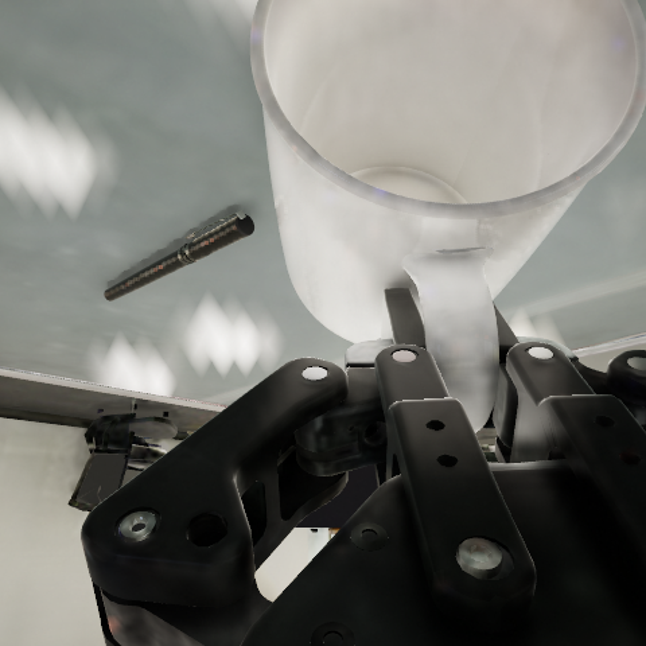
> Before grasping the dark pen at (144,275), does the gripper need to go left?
Yep.
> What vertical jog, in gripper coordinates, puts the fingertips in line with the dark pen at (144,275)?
54 millimetres down.
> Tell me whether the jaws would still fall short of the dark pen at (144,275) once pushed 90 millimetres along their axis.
Yep.
